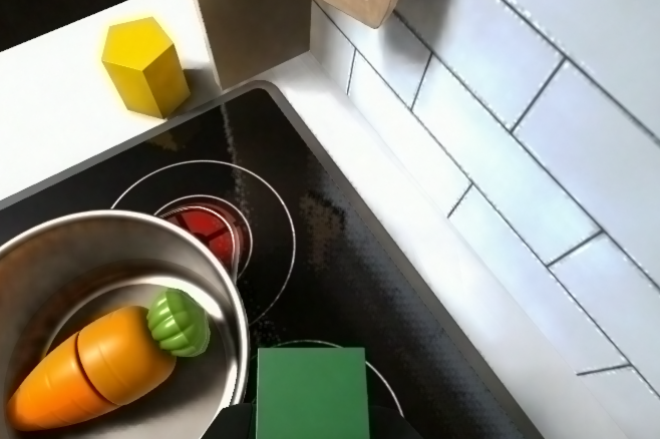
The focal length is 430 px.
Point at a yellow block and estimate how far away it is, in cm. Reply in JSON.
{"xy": [146, 66], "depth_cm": 23.2}
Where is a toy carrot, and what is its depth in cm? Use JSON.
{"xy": [69, 395], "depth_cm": 17.0}
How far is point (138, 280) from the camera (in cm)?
22.4
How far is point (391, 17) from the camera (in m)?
0.199
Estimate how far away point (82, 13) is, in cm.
107.7
